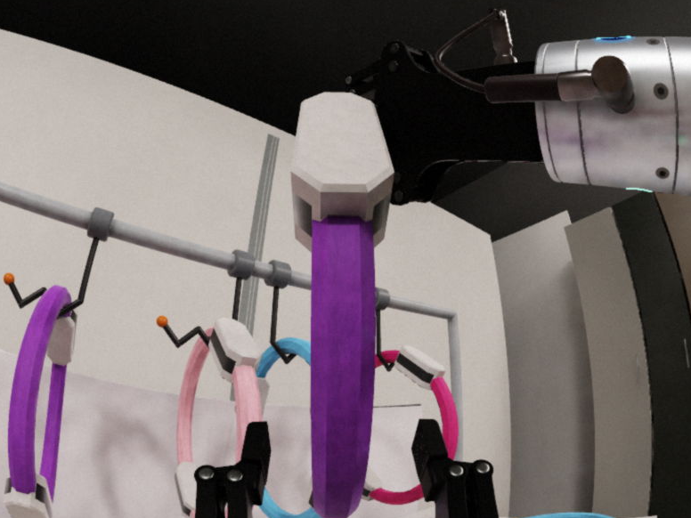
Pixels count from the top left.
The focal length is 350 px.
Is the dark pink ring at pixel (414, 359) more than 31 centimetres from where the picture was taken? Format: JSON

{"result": true}

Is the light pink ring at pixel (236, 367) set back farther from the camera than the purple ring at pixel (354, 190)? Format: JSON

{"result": true}

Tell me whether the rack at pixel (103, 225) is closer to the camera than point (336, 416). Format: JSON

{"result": false}

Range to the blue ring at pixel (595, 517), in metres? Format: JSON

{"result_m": 0.424}

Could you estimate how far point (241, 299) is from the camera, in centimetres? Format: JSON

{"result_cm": 94.9}

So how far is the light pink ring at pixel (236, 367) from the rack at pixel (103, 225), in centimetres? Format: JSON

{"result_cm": 23.8}

